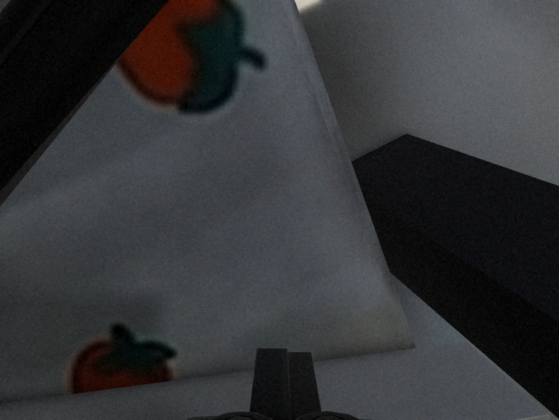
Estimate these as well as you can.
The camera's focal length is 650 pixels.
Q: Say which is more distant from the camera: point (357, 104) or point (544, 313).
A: That's point (357, 104).
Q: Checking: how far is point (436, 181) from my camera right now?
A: 29.9 inches, roughly.
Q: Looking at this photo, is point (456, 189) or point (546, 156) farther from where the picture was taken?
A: The more distant is point (546, 156).
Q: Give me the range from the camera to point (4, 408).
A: Around 7.2 inches.
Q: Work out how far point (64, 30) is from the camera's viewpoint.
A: Depth: 1.0 inches.
